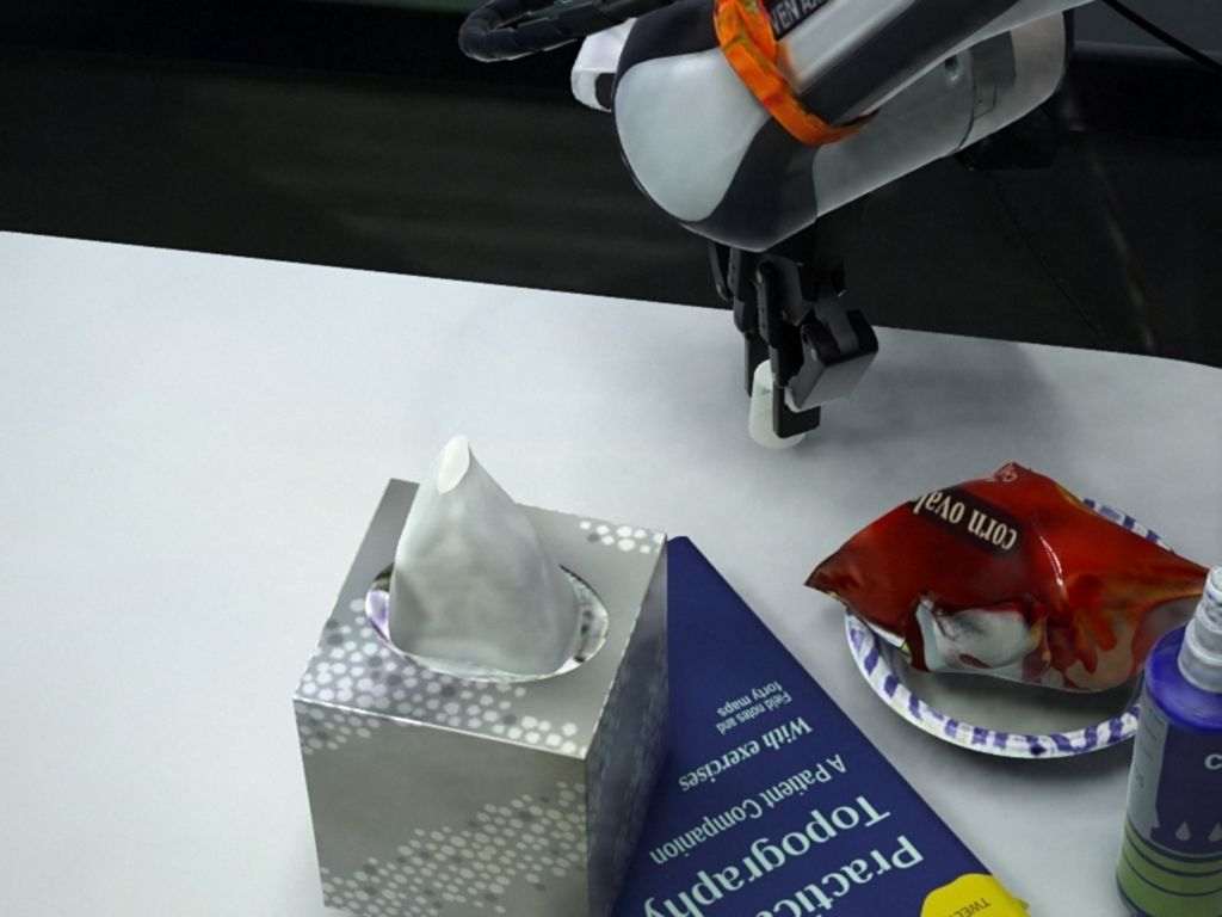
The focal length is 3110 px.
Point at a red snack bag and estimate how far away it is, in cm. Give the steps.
Location: (985, 554)
Edge pixels: (957, 672), (1062, 487)
Size in pixels = √((1062 - 957)² + (672 - 487)²) = 213 px
Actual size ≈ 8.8 cm
Distance = focal length · actual size / size in pixels = 3110 · 8.8 / 213 = 128.5 cm
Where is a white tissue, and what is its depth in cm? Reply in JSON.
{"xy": [456, 568], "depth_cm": 108.5}
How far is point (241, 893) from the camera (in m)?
1.274
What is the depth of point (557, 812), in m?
1.124
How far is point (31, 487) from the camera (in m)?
1.437
